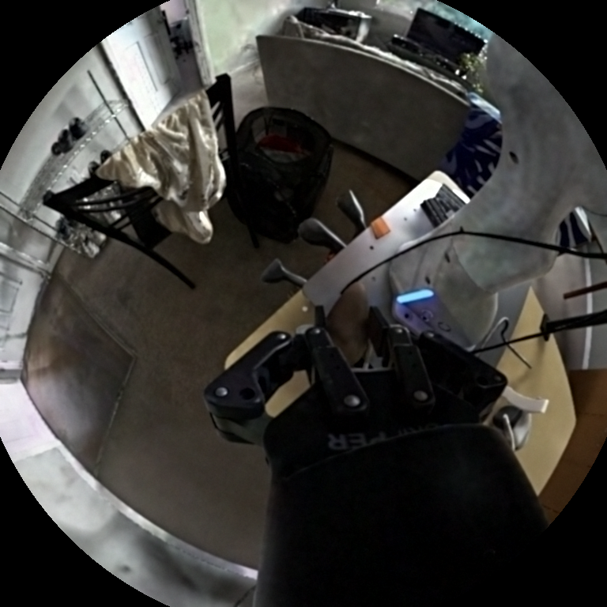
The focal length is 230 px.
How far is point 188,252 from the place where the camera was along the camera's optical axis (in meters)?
1.13

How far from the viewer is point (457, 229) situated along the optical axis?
195 mm

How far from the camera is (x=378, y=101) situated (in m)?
0.75

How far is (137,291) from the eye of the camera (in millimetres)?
1070

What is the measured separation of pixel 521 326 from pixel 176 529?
203.5 cm

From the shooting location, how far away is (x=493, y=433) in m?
0.03

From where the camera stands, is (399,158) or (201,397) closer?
(201,397)

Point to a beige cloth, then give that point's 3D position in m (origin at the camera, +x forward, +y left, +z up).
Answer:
(162, 161), at (0.291, 0.246, 0.248)

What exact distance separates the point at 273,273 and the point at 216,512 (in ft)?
4.74

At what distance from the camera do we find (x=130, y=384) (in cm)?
97.4

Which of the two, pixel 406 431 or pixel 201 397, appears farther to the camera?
pixel 201 397

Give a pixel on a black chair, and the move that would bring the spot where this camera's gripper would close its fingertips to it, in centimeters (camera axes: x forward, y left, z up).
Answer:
(142, 228), offset (47.9, 60.9, 27.8)

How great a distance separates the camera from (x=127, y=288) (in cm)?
106.7

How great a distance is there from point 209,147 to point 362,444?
19.78 inches

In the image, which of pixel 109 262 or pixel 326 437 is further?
pixel 109 262

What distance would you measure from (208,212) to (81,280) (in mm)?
1060

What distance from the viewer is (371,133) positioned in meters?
1.00

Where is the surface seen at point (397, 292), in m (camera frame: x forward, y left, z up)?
(0.326, -0.142, 0.016)

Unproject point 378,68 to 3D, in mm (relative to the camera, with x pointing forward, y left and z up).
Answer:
(558, -316, 996)
